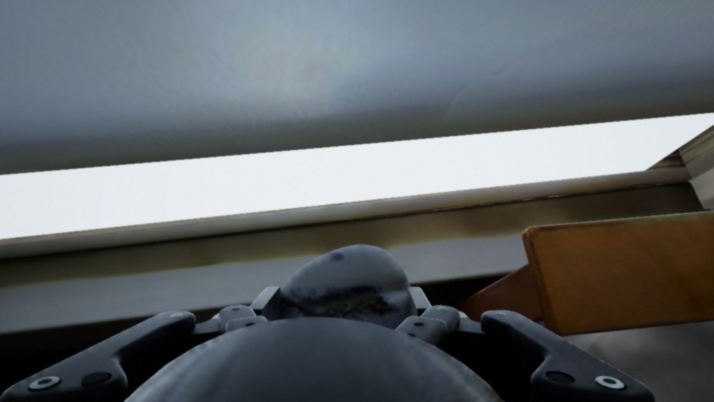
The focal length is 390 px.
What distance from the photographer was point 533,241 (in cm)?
24.1

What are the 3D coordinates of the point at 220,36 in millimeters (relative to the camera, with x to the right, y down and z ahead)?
(-48, -58, 140)

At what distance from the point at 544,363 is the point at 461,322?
46 mm

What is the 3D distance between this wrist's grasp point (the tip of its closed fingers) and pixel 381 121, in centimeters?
10.2

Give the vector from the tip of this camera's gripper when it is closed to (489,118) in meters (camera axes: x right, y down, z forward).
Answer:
(0.085, -0.099, 0.044)

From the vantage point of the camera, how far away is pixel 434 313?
0.135 meters

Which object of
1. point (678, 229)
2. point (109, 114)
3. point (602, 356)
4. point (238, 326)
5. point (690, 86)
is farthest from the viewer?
point (602, 356)

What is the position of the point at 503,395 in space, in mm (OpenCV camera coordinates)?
(46, 61, 124)

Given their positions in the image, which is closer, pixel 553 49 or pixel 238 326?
pixel 238 326

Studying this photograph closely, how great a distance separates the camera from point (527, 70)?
186 millimetres

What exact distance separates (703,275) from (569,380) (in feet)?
0.704

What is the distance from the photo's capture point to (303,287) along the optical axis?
0.166 m

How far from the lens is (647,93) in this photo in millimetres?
224

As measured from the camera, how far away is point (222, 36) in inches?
5.51

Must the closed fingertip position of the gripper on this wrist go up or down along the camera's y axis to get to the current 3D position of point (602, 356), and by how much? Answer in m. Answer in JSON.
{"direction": "down", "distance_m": 0.089}

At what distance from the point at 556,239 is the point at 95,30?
249mm

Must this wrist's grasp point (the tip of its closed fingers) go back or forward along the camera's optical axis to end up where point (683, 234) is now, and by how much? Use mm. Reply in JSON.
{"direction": "forward", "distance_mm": 54}

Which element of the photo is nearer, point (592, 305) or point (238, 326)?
point (238, 326)

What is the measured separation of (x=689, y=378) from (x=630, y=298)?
179mm

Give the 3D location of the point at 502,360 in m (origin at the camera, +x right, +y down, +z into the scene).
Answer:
(0.047, 0.051, 0.127)

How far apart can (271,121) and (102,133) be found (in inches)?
3.26

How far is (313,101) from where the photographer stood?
0.189 m

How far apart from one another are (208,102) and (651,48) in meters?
0.204

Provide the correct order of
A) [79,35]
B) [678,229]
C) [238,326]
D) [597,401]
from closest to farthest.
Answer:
[597,401] < [238,326] < [79,35] < [678,229]

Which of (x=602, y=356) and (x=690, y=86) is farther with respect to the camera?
(x=602, y=356)

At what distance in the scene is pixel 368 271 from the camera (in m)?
0.169

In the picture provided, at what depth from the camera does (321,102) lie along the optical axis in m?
0.191
